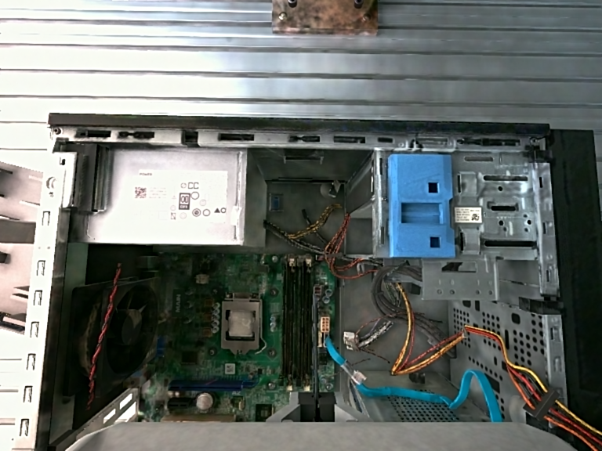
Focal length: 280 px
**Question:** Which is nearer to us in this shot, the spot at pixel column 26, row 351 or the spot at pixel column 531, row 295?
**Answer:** The spot at pixel column 26, row 351.

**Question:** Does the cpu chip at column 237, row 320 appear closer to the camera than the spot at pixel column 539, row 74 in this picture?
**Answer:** Yes.

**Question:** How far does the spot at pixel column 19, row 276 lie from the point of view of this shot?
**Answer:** 37.1 cm.

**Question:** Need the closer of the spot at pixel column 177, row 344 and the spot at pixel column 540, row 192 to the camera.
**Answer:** The spot at pixel column 540, row 192.

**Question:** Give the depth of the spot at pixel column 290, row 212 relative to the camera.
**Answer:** 37.9 cm.

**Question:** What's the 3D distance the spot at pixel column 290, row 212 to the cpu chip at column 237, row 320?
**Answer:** 15.5 cm.

